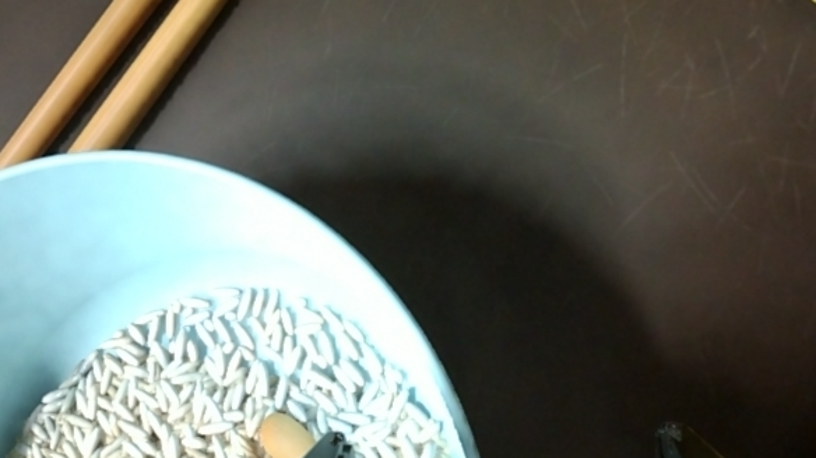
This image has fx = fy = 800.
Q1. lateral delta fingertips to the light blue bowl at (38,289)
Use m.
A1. left 0.082 m

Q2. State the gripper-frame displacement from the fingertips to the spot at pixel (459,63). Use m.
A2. left 0.006 m, up 0.026 m and forward 0.084 m

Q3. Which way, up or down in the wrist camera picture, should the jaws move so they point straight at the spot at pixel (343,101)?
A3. up

